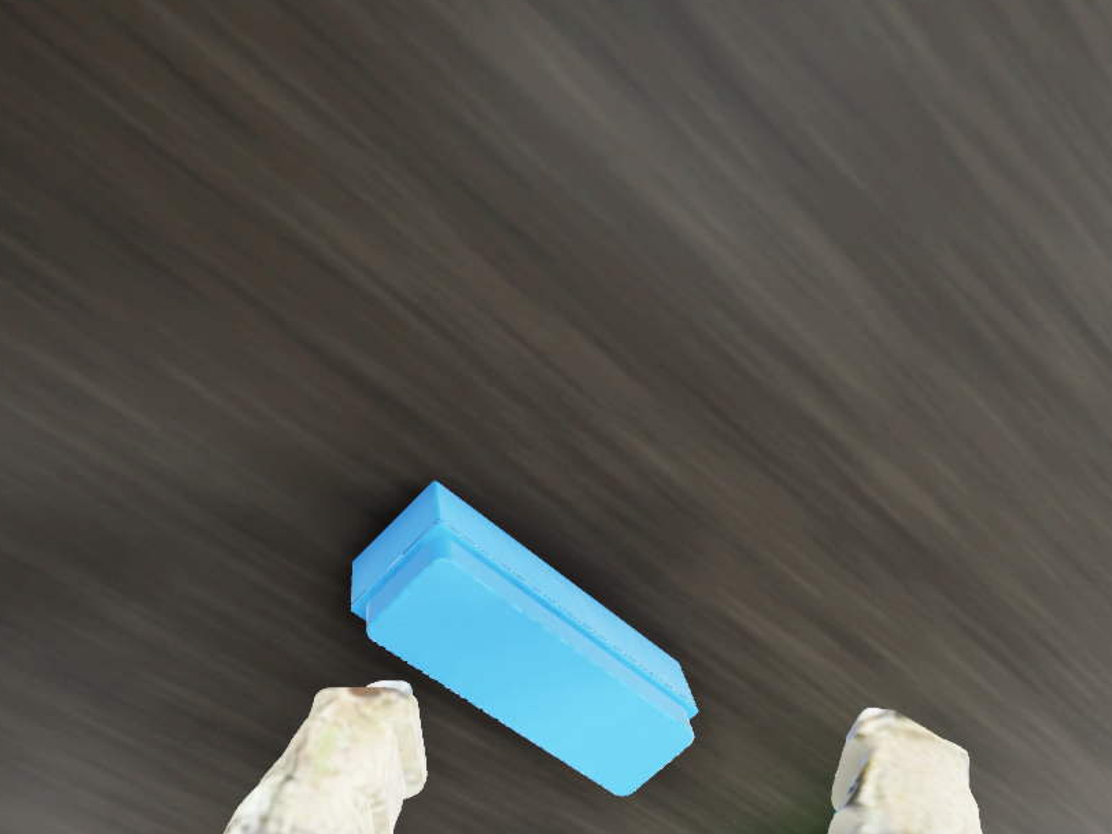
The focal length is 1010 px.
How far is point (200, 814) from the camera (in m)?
0.172
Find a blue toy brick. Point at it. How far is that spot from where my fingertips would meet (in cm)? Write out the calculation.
Where the fingertips would meet: pixel (548, 684), depth ≈ 13.1 cm
Blue toy brick: pixel (435, 561), depth ≈ 13.5 cm
Forward = object depth − fingertip depth = 13.5 − 13.1 = 0.4 cm
Right of the fingertips ≈ -1.5 cm
Down from the fingertips ≈ -1.5 cm
Total distance = √(forward² + right² + down²) = √(0.4² + (-1.5)² + (-1.5)²) = 2.2 cm
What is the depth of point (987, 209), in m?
0.143
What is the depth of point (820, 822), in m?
0.199
